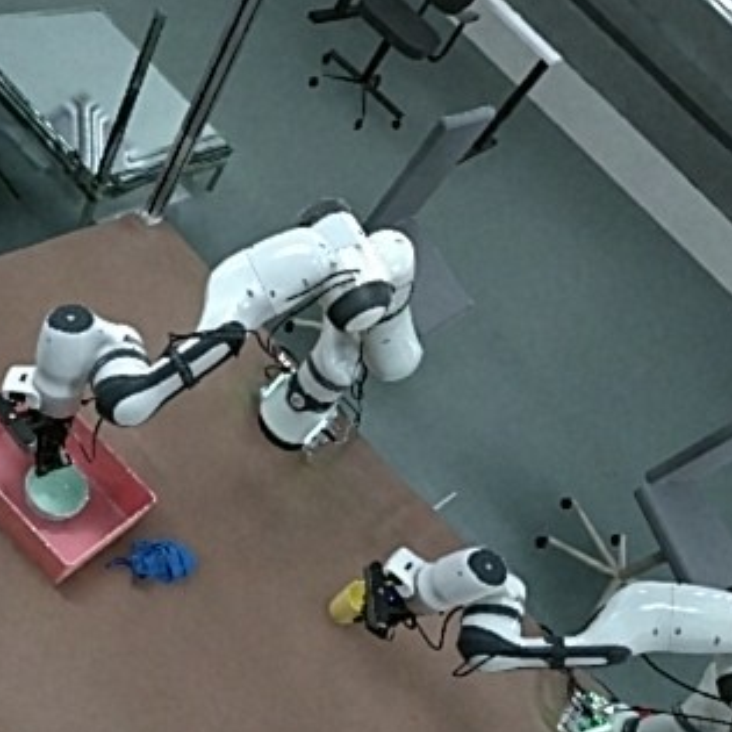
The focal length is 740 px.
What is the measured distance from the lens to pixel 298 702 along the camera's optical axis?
4.420 feet

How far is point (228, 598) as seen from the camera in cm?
140.5

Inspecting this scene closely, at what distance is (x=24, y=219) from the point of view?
2.809m

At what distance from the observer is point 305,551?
160.3 centimetres

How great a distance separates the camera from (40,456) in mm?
1244

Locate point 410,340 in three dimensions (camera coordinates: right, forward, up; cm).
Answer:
(6.5, 154.5, 3.4)

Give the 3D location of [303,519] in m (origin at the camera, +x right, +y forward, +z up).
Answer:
(-0.148, 1.660, -0.349)

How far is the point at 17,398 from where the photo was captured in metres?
1.141

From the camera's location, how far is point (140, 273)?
6.101 ft

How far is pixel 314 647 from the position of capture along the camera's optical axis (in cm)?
145.5

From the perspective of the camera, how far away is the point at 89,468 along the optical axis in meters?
1.378
